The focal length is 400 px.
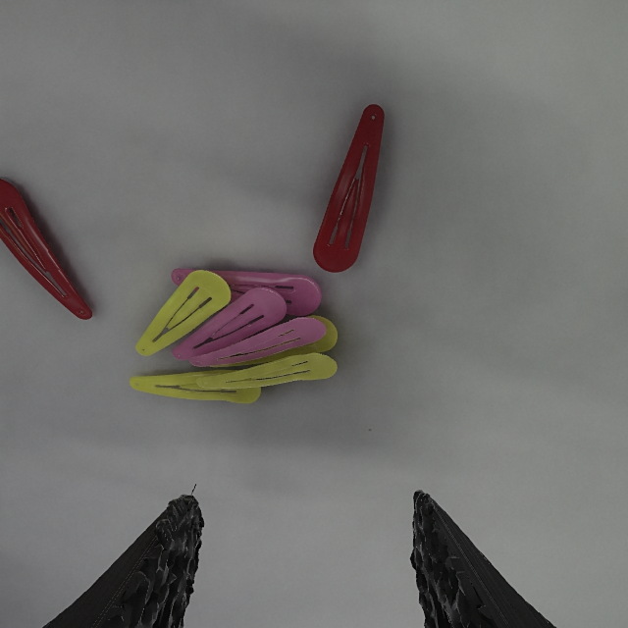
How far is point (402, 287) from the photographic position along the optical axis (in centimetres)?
12.1

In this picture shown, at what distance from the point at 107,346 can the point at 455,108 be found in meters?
0.125

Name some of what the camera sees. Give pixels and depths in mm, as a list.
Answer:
- pink hair clip [309, 333]: 116 mm
- red hair clip [366, 136]: 99 mm
- yellow hair clip [317, 364]: 124 mm

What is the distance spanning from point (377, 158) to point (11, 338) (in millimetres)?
127

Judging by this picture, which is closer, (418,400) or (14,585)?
(418,400)

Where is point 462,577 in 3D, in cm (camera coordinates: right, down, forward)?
(2.6, 4.7, 7.0)

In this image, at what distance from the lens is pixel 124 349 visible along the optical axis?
130mm

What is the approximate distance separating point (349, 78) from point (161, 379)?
4.11 inches

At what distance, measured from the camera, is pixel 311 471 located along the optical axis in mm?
154

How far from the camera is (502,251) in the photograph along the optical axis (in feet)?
0.380

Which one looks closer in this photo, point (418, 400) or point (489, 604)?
point (489, 604)

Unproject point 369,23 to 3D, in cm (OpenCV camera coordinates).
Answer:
(1.3, -6.8, 9.2)

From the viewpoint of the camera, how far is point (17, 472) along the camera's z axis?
0.154 metres

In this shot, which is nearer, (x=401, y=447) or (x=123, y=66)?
(x=123, y=66)

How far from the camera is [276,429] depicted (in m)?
0.145

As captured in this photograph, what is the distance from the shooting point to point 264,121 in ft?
0.332

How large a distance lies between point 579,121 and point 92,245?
0.448 ft

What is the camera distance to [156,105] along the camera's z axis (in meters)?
0.100
